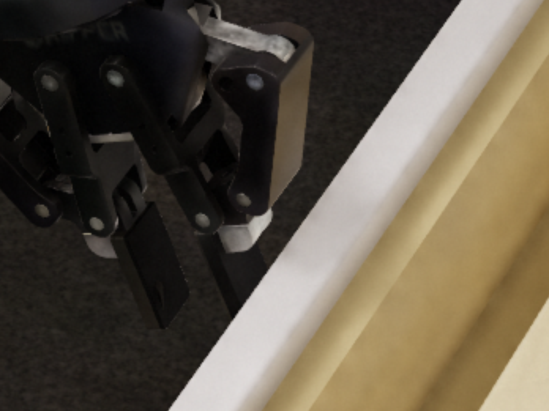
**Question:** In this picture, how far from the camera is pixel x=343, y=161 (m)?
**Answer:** 2.38

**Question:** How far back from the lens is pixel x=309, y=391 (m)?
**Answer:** 1.24

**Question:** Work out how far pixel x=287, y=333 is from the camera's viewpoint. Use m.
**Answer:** 1.23

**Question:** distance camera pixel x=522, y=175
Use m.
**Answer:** 1.40

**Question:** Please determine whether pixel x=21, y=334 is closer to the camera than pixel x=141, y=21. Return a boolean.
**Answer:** False

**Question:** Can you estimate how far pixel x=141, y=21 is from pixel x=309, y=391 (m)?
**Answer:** 0.13

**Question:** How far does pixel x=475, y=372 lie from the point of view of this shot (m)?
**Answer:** 1.39

